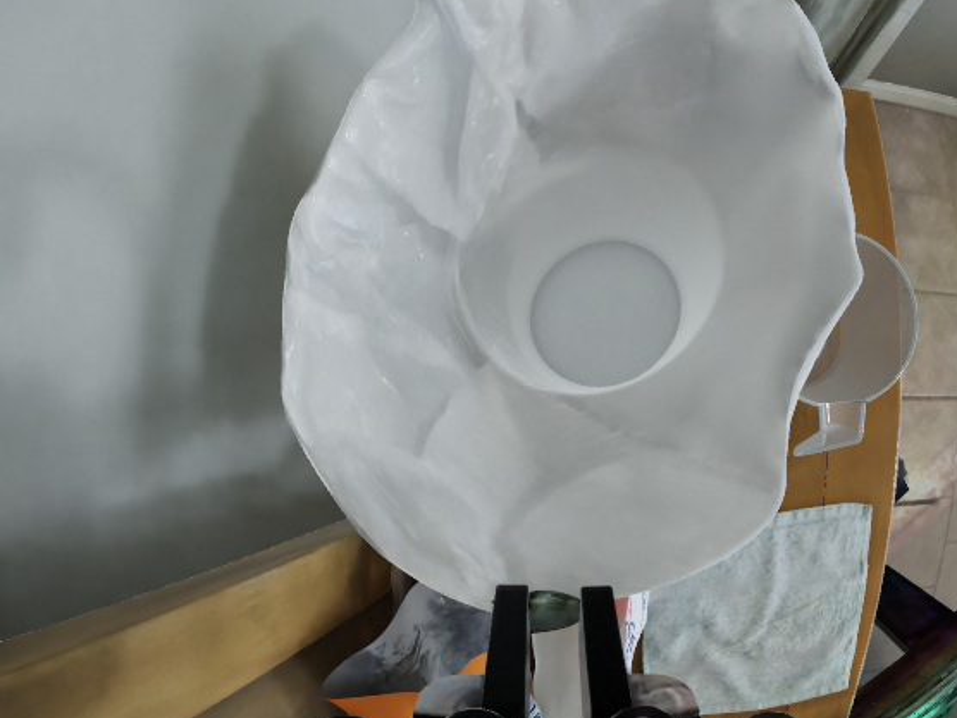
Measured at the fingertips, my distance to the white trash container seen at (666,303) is 14 in.
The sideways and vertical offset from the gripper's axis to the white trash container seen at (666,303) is 4 in to the right and 2 in up.
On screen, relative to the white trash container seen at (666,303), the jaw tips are lower.
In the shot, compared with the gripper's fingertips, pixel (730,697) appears lower.
